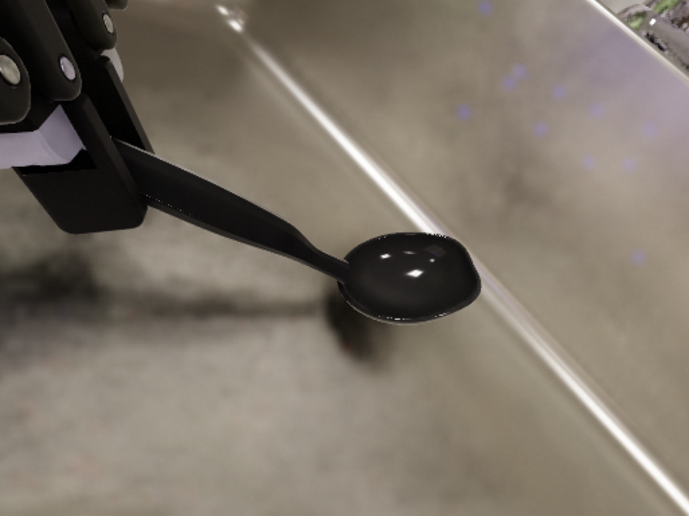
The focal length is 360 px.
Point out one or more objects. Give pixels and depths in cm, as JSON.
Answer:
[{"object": "black spoon", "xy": [423, 284], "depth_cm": 18.6}]

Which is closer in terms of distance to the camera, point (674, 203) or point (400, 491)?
point (400, 491)

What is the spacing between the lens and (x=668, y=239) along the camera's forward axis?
0.607ft

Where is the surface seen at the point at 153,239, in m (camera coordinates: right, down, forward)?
(-0.073, -0.007, 0.146)

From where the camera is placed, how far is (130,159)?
0.357 ft

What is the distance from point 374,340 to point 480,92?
168mm

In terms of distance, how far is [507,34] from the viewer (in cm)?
20.3

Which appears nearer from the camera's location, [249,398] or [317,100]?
[249,398]

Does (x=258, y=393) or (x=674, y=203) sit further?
(x=674, y=203)

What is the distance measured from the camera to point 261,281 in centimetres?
16.1

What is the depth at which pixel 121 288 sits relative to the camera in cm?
12.8

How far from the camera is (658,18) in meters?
0.19

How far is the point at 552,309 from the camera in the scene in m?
0.23

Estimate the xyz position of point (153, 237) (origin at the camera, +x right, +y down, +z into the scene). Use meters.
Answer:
(-0.073, -0.008, 0.147)

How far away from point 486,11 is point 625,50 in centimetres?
7.9

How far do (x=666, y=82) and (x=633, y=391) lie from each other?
181 millimetres

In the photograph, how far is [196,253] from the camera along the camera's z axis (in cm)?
15.3

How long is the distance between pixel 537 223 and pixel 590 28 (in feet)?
0.36
